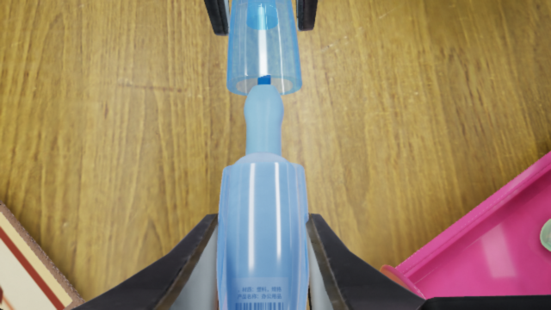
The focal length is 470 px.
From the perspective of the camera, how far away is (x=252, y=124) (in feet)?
0.481

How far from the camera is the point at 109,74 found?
0.333 metres

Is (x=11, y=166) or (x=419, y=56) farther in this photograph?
(x=419, y=56)

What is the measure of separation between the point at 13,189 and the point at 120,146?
0.233 feet

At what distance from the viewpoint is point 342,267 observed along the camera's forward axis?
9.9cm

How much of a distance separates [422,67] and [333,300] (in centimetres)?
28.2

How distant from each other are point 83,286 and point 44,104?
0.129 metres

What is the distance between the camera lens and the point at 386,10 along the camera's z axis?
0.352 meters

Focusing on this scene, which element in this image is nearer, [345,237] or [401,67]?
[345,237]

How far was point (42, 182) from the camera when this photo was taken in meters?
0.304

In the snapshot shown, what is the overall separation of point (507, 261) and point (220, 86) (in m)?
0.210

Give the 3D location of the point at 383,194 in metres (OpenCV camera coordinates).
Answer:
(0.069, 0.025, 0.301)

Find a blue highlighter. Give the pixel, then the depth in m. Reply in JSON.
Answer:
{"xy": [264, 195], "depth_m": 0.135}

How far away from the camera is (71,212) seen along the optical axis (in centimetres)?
29.6

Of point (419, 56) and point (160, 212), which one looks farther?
point (419, 56)

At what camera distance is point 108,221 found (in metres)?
0.294

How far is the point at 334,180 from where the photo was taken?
30.4 centimetres

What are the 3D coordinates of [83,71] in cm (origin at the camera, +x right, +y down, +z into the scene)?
(-13.5, -5.9, 33.3)
